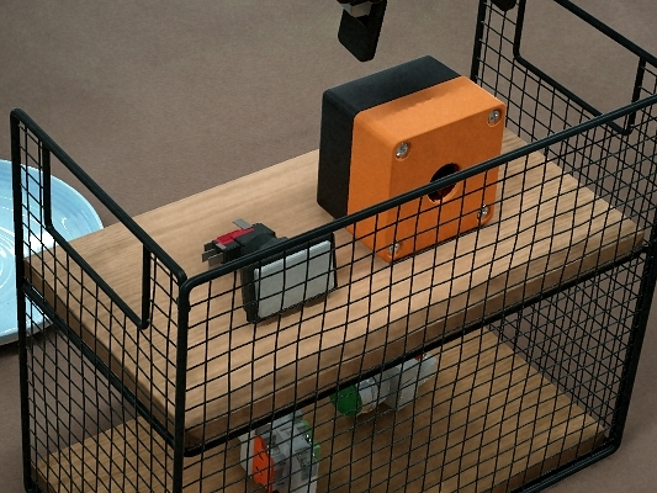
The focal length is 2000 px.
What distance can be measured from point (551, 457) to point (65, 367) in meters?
0.289

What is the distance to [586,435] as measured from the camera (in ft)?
3.735

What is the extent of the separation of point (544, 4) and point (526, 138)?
7.46 inches

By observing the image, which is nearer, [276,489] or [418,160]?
[418,160]

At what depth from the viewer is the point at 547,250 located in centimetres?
103.6

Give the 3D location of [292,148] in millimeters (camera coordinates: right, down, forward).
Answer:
(-25, -67, 1374)

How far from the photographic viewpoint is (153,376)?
3.069 ft

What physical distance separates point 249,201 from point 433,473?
0.187m

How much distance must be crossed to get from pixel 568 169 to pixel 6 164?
0.384 m

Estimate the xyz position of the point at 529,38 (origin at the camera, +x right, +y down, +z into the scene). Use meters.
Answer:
(0.152, -0.157, 1.513)

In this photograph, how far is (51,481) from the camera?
3.536 ft

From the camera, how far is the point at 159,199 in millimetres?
1317

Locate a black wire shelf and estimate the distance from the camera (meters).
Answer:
(284, 367), 0.947 meters

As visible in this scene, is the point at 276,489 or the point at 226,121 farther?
the point at 226,121

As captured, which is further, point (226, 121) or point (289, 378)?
point (226, 121)

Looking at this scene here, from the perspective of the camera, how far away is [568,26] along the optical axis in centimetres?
153.1

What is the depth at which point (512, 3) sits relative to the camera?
0.992 meters

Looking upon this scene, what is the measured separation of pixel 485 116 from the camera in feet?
3.289
